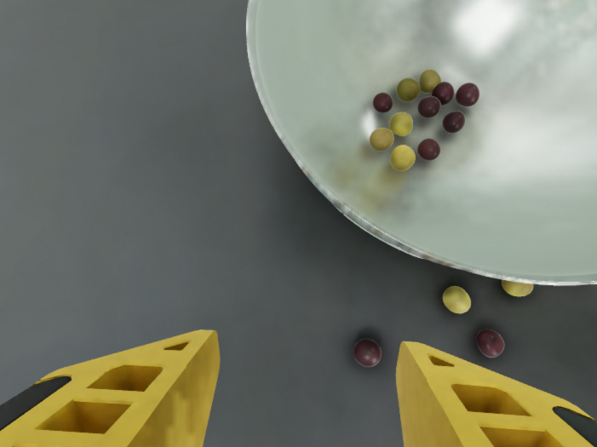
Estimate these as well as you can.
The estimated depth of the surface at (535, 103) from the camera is 20.0 centimetres.
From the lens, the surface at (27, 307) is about 19.6 centimetres away.
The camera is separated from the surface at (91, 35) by 24.2 centimetres.
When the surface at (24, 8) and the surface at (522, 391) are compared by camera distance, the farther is the surface at (24, 8).
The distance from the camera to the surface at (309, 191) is 20.9 centimetres.
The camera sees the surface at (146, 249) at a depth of 20.2 centimetres.
